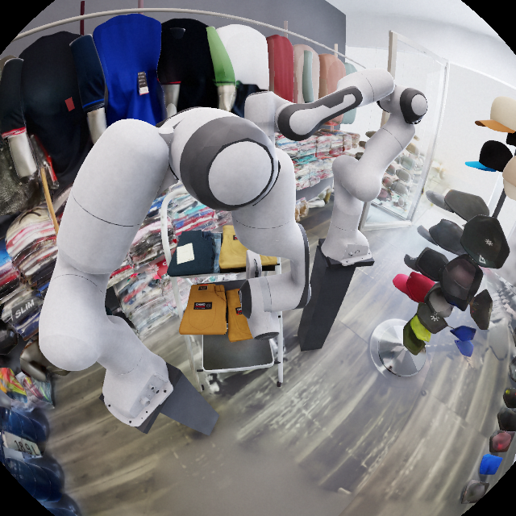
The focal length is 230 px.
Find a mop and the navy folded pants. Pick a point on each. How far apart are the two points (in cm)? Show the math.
Mop: at (55, 222), depth ≈ 66.6 cm
Navy folded pants: at (197, 253), depth ≈ 85.8 cm
Gap in the image plane ≈ 62.4 cm
Depth gap = 85.8 − 66.6 = 19.2 cm
Total distance = √(gap in the image plane² + depth gap²) = √(62.4² + 19.2²) = 65.3 cm
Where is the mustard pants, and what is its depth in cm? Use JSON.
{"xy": [210, 314], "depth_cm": 93.6}
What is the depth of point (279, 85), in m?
1.251
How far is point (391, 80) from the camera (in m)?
0.436
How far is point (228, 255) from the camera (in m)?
0.786
